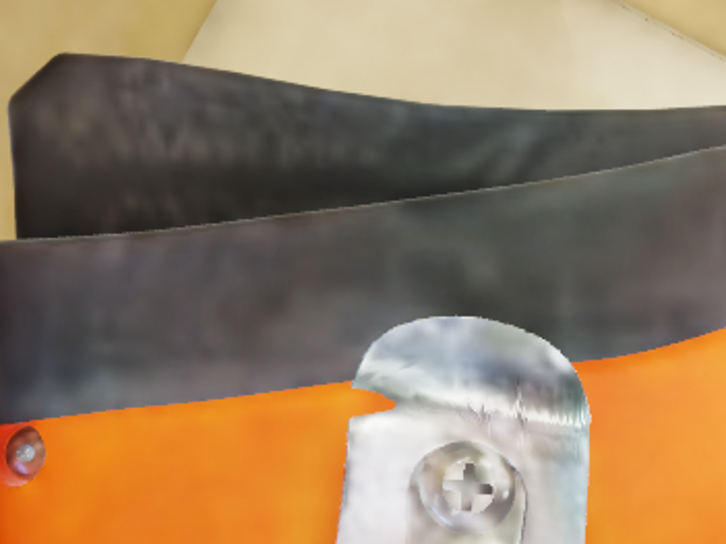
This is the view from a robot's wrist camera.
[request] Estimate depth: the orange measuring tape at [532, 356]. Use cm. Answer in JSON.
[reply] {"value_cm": 8.8}
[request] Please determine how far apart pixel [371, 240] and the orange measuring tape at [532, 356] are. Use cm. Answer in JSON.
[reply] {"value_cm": 1.6}
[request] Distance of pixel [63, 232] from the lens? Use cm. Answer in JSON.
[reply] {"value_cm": 9.8}
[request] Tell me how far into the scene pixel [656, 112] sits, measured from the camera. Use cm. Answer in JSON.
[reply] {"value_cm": 9.9}
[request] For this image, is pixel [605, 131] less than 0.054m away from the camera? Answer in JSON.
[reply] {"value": false}
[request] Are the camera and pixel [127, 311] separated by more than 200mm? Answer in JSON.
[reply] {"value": false}
